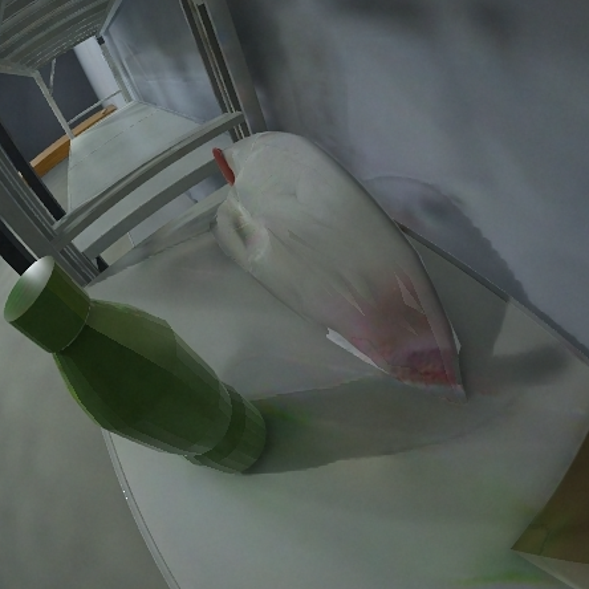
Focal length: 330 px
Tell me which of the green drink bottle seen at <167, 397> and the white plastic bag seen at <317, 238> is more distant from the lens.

The white plastic bag.

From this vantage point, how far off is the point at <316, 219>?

255 mm.

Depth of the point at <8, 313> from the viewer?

87 mm.

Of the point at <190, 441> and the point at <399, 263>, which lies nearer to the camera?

The point at <190, 441>.

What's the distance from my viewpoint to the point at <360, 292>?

247 mm.

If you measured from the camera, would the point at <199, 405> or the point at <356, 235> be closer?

The point at <199, 405>.

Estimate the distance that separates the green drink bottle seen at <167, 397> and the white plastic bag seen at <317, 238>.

173 mm.

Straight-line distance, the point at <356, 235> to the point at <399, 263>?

38 mm.

